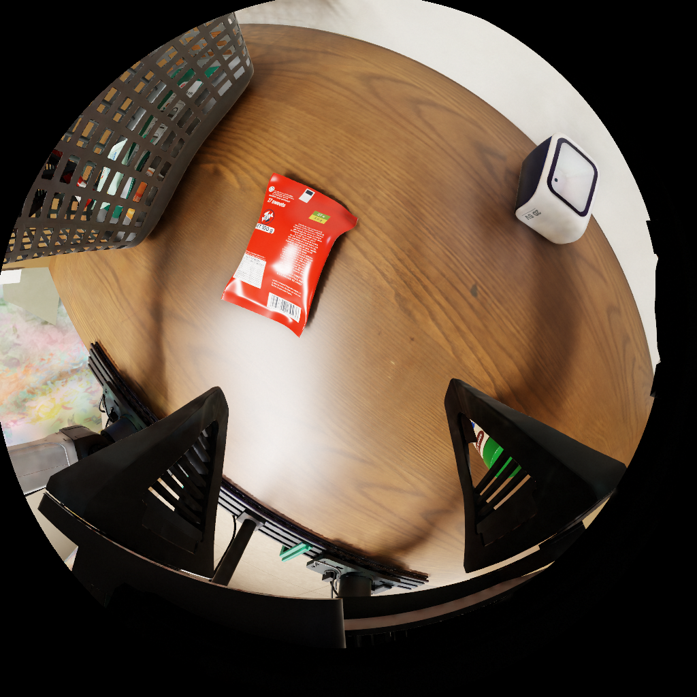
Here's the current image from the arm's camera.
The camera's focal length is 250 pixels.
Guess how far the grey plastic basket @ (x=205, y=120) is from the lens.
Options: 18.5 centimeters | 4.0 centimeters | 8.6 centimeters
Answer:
18.5 centimeters
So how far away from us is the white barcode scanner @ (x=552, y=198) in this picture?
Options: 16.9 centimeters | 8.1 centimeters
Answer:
16.9 centimeters
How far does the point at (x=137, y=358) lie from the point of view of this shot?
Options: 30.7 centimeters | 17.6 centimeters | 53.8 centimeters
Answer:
30.7 centimeters
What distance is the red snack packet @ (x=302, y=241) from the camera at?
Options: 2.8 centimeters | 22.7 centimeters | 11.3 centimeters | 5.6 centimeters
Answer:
22.7 centimeters
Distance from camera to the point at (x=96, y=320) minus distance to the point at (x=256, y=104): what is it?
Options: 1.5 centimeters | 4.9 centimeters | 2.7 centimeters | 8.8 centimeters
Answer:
8.8 centimeters
